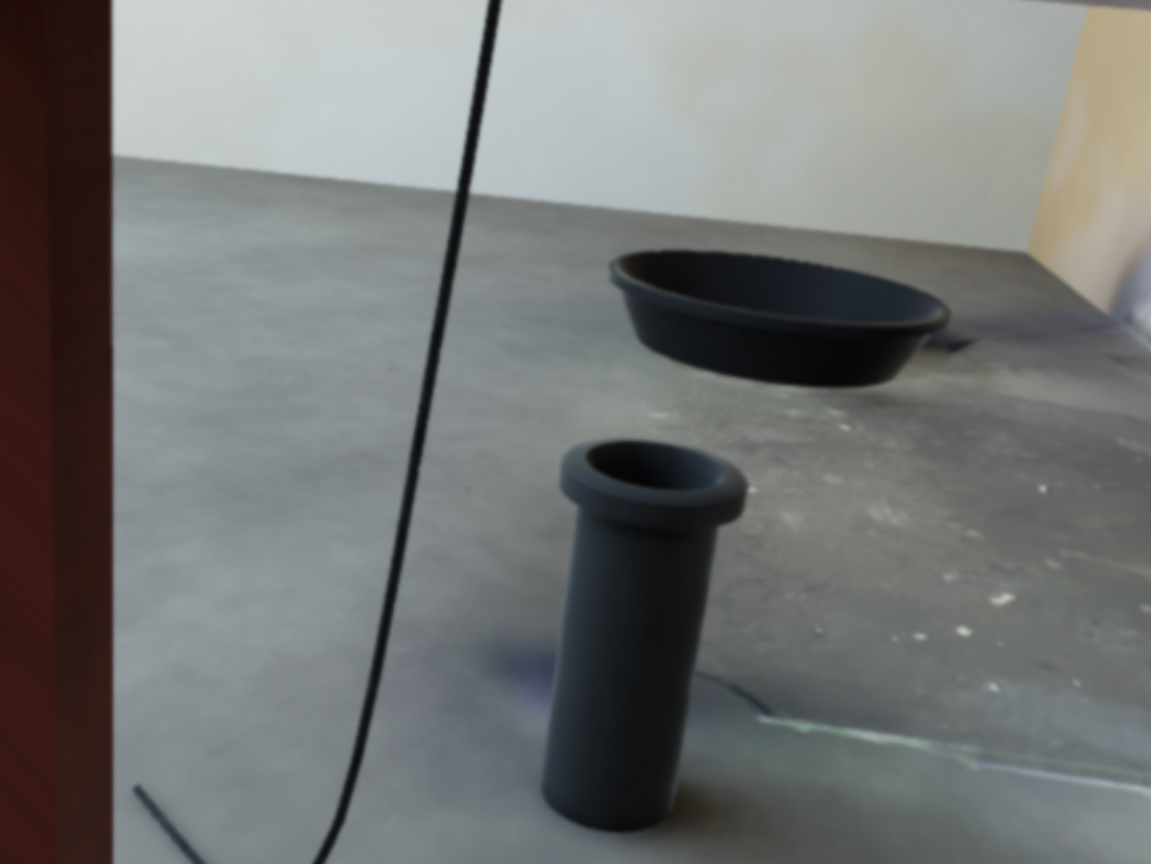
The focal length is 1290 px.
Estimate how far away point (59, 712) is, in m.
0.544
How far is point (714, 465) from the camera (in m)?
0.866
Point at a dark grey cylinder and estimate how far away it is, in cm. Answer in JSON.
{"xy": [616, 783], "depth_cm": 87.9}
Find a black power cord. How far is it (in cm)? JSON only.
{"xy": [469, 147], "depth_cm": 57.9}
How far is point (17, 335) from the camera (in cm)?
48.9
